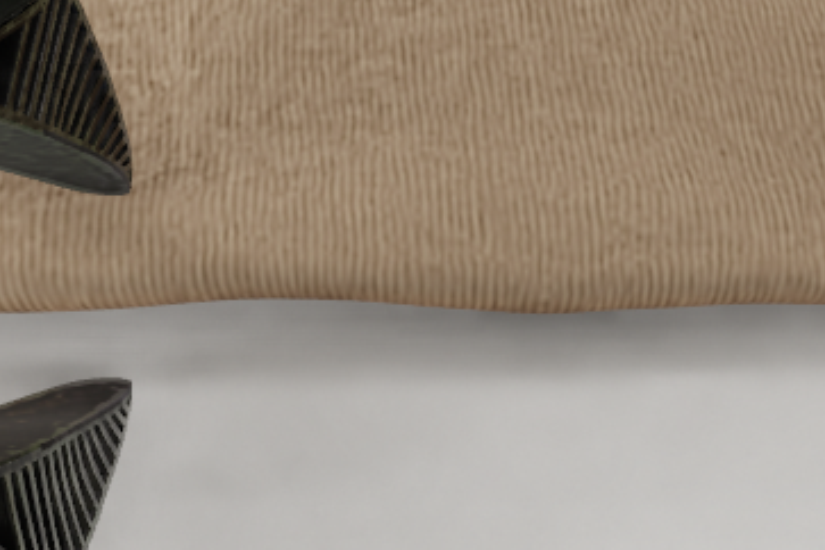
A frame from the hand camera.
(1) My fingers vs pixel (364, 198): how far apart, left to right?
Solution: right 4.6 centimetres
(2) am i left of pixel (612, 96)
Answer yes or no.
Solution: yes
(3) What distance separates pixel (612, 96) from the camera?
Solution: roughly 22.3 centimetres
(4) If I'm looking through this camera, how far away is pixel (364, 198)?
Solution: roughly 20.8 centimetres
